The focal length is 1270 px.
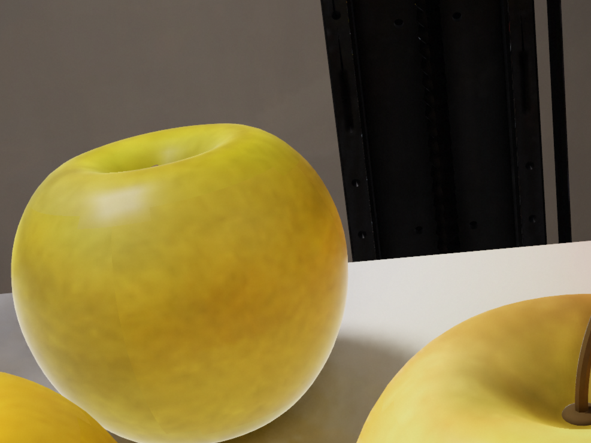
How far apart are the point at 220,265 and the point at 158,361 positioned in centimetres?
2.4

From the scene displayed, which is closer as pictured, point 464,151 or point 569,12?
point 464,151

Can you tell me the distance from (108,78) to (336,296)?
46.67 inches

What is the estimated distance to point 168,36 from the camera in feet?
4.630

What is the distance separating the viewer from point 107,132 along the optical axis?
4.798 ft

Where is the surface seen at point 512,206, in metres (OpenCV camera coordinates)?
(0.158, -0.011, 0.922)

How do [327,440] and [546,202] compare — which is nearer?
[327,440]

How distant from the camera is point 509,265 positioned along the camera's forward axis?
36.7 centimetres

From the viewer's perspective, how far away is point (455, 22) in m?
0.870

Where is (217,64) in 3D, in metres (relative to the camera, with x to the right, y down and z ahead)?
(-0.088, -0.176, 1.422)

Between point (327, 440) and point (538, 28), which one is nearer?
point (327, 440)

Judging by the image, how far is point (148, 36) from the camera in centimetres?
141.3

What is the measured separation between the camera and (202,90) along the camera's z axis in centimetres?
143.5

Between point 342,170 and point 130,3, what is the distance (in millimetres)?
588

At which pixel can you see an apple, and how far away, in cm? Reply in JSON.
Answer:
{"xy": [207, 249], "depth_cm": 26.2}

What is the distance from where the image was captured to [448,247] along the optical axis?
90.4 centimetres

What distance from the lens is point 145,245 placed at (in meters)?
0.261

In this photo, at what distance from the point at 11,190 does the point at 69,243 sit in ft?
4.156
